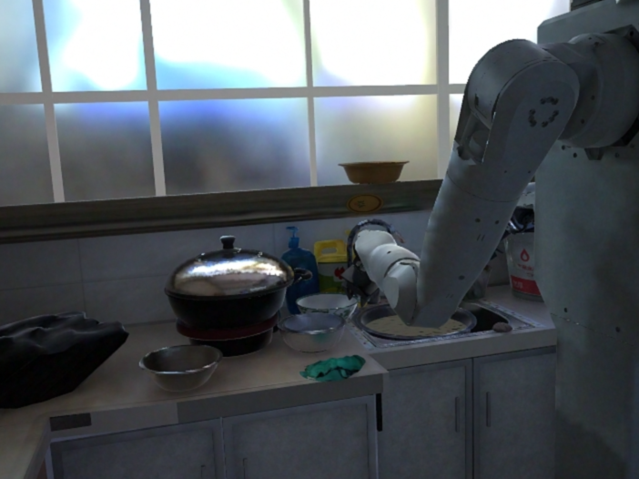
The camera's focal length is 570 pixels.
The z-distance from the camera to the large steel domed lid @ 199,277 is 138 cm.
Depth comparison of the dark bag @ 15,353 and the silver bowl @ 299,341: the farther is the silver bowl.
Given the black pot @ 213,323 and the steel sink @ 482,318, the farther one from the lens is the steel sink.
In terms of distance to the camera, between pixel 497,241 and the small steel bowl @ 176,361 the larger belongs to the small steel bowl @ 176,361.
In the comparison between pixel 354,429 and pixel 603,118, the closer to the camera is pixel 603,118.
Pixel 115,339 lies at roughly 131 cm from the camera.
